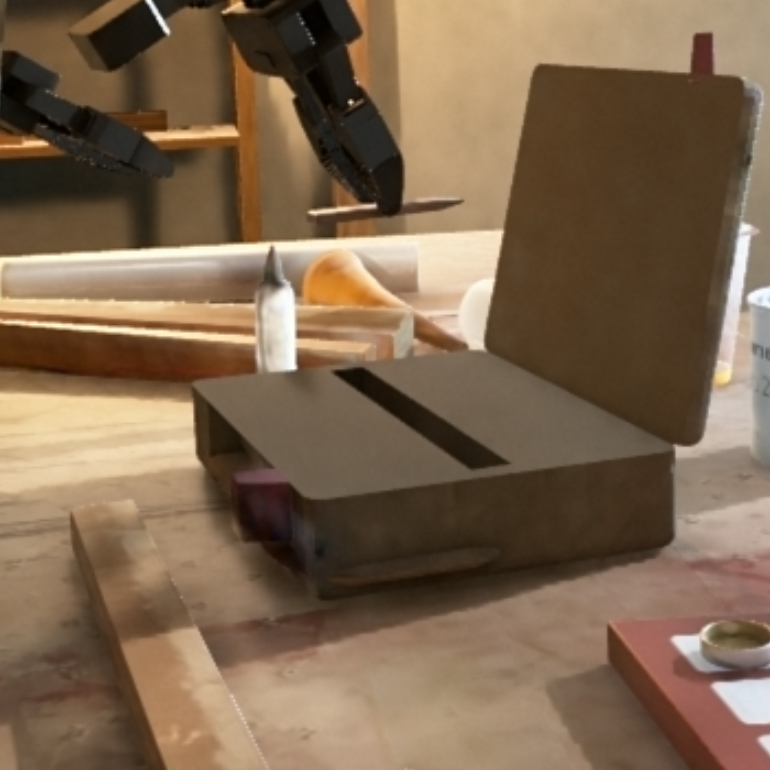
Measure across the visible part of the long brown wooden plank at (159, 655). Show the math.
Actual size ≈ 4.7 cm
Edges: (116, 677), (199, 635)
Size in pixels = √((199 - 116)² + (677 - 635)²) = 93 px
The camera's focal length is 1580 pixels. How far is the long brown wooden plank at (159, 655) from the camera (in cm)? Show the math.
Depth = focal length · actual size / size in pixels = 1580 · 4.7 / 93 = 79.8 cm
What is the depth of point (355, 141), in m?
1.031
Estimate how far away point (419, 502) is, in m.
0.942
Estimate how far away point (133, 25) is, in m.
0.952
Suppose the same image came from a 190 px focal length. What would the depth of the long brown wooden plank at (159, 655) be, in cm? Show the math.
Depth = focal length · actual size / size in pixels = 190 · 4.7 / 93 = 9.6 cm
